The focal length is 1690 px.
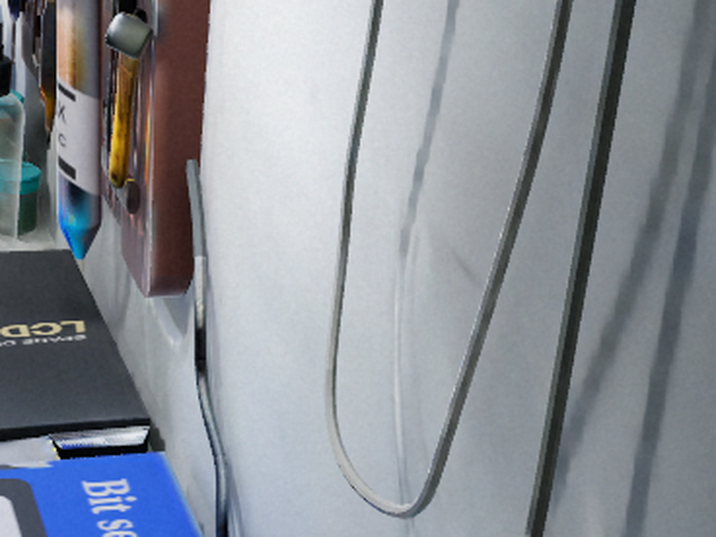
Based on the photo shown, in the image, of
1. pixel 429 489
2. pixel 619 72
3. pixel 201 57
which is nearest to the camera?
pixel 619 72

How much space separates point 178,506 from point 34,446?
0.07m

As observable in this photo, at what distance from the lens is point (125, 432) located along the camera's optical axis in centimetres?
66.8

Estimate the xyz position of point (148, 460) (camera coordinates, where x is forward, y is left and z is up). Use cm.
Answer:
(64.5, 7.9, -7.2)

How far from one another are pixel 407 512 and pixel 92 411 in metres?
0.30

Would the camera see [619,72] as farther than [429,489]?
No

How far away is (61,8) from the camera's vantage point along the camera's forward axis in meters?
0.68

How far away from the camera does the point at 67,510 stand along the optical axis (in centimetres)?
60.7

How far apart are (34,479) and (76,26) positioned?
0.18m

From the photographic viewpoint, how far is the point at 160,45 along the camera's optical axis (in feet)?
1.96

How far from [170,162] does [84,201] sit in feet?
0.32

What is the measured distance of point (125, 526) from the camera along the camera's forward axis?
0.60 metres

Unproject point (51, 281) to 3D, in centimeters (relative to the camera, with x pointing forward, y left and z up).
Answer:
(78.1, 14.1, -0.6)

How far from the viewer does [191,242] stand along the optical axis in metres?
0.63

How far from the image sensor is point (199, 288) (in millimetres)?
610

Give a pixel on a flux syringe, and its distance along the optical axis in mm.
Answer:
(72, 55), 684 mm

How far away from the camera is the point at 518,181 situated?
1.104 feet

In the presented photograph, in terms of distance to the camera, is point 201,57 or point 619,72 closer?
point 619,72
